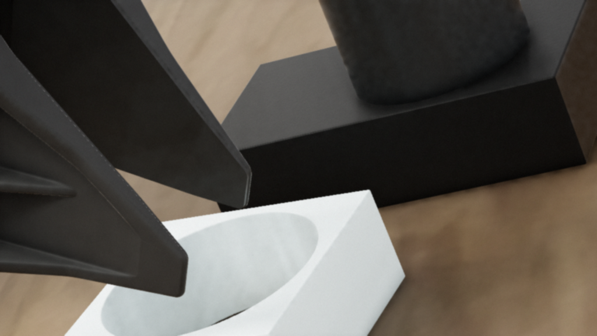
<question>Estimate how far from the lens the spot at pixel 302,148 is.
Options: 379 millimeters | 679 millimeters</question>
<answer>679 millimeters</answer>
<question>What distance separates the spot at pixel 368,87 from the camera?
Options: 970 millimeters | 674 millimeters | 469 millimeters</question>
<answer>674 millimeters</answer>
<question>Find the depth of the spot at pixel 593,289.
Options: 150 millimeters | 588 millimeters | 297 millimeters</question>
<answer>588 millimeters</answer>
<question>If I'm looking through this camera, how far away is the spot at pixel 318,235?
Options: 354 millimeters | 1816 millimeters | 1053 millimeters | 611 millimeters</question>
<answer>611 millimeters</answer>
<question>Give me the range from the camera to the spot at pixel 155,122.
Options: 285 millimeters | 588 millimeters | 67 millimeters | 138 millimeters</question>
<answer>588 millimeters</answer>
<question>camera to the spot at pixel 192,219 distance pls
Options: 1024 millimeters | 653 millimeters | 2518 millimeters | 1606 millimeters</question>
<answer>653 millimeters</answer>
<question>Please determine how far apart the spot at pixel 155,122 and the spot at pixel 192,219 are.
Options: 34 millimeters | 70 millimeters | 49 millimeters</question>
<answer>70 millimeters</answer>
